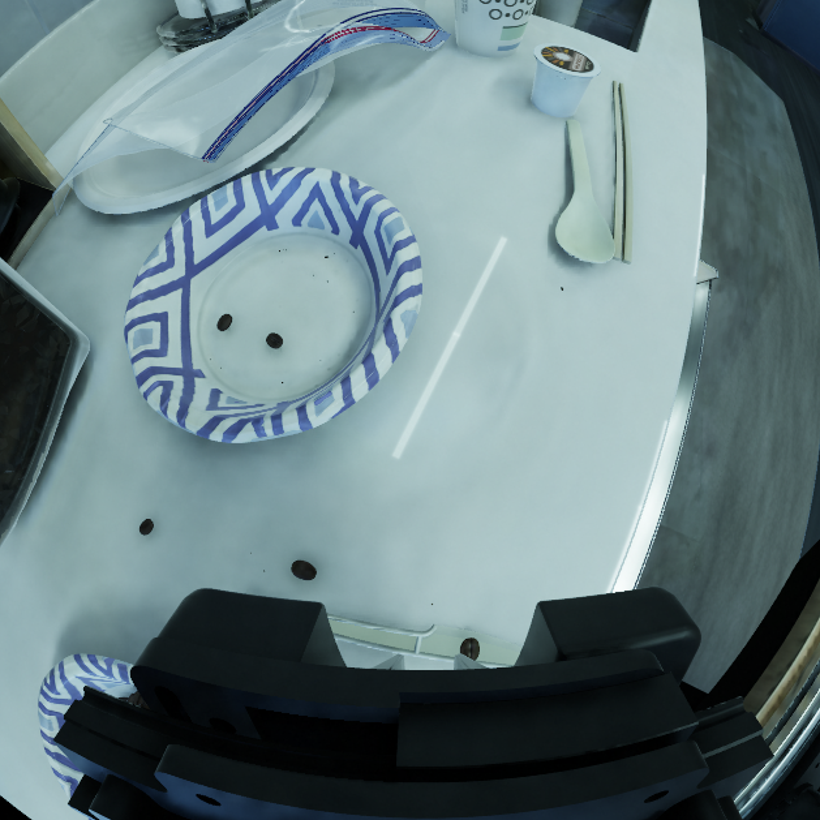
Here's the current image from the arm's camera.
My fingers reach the clear zip bag located at (x=282, y=52) once I move 8 centimeters left, 27 centimeters up and 11 centimeters forward.
My fingers reach the nearly empty bowl located at (x=329, y=245) once I move 6 centimeters left, 16 centimeters up and 13 centimeters forward.
My fingers reach the white coffee pod located at (x=562, y=95) once I move 10 centimeters right, 28 centimeters up and 19 centimeters forward.
